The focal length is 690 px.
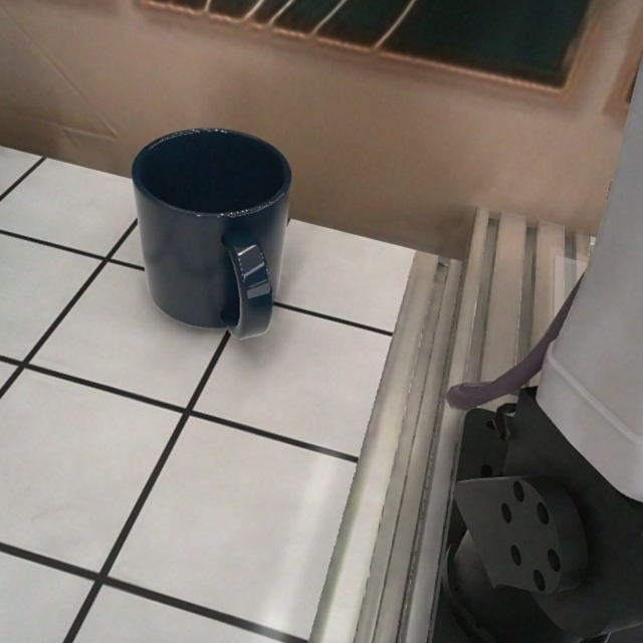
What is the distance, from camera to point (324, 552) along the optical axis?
1.084 feet

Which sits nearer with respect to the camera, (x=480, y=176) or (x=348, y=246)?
(x=348, y=246)

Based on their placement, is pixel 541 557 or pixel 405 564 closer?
pixel 541 557

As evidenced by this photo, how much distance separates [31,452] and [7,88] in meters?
0.381

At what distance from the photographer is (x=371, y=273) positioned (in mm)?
479

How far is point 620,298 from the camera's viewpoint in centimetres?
18.2

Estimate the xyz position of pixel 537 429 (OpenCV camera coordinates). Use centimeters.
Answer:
(6.9, 3.4, 21.9)

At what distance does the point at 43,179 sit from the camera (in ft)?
1.696

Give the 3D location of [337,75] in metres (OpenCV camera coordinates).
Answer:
(0.012, -0.183, 0.510)

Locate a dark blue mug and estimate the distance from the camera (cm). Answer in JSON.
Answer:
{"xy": [195, 258], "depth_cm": 37.5}

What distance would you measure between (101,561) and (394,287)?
254 mm

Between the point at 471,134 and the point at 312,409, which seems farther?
the point at 471,134

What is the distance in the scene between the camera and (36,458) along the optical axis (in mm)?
350

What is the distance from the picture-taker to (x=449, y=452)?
381mm

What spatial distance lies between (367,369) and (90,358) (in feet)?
0.535

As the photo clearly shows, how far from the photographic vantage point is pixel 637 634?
12.29 inches

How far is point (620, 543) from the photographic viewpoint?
18.5 cm

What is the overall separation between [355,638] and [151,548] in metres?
0.105
